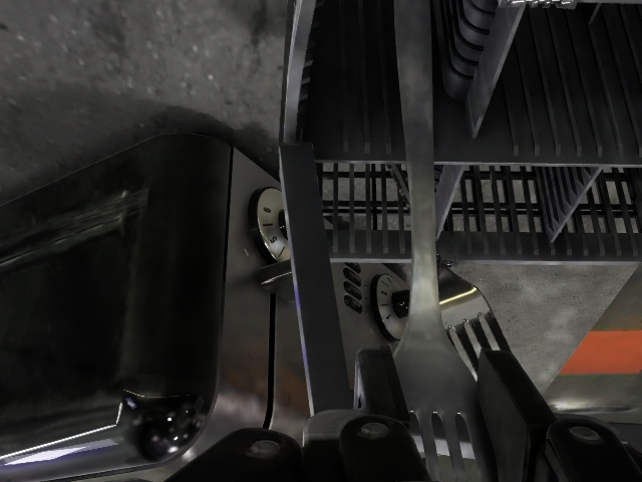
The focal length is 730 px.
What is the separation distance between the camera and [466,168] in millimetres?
459

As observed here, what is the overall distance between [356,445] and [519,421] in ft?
0.121

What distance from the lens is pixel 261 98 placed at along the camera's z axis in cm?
39.9

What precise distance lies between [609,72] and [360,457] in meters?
0.203

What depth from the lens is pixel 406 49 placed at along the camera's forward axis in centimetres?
22.1

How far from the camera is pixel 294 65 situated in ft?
0.658

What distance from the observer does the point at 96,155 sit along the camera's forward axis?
44.3cm

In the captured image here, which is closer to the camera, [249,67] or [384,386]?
[384,386]

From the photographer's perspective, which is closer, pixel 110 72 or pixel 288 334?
pixel 110 72

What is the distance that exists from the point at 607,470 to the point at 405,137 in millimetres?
115

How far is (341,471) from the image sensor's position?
0.119 m

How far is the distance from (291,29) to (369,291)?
11.11 inches

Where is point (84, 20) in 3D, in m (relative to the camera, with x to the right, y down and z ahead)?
(-0.113, -0.105, 0.347)

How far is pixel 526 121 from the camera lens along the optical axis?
25.1 centimetres

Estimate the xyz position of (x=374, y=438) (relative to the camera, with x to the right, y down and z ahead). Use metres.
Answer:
(0.009, 0.032, 0.118)

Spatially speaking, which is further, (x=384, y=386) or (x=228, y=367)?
(x=228, y=367)

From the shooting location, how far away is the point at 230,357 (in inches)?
14.10

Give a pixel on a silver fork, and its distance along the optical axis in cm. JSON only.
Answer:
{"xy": [426, 348], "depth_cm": 17.6}
